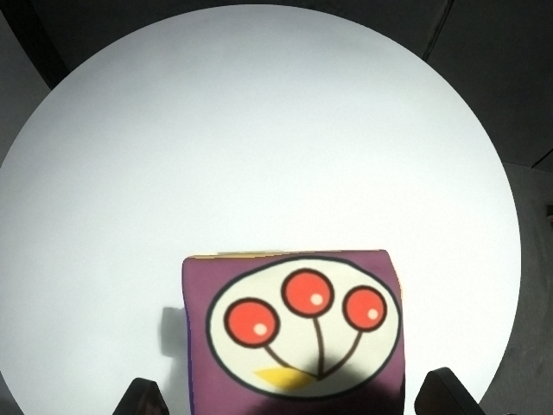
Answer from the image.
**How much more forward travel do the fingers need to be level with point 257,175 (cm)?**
21.8 cm

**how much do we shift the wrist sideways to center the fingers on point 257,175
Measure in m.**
left: 0.027 m

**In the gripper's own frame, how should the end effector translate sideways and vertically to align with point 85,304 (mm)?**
left: 224 mm; down: 71 mm

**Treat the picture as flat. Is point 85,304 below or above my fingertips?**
above

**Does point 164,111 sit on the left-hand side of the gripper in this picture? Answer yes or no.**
yes

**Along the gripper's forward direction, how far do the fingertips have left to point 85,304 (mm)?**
128 mm

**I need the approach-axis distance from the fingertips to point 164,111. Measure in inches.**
11.0 in

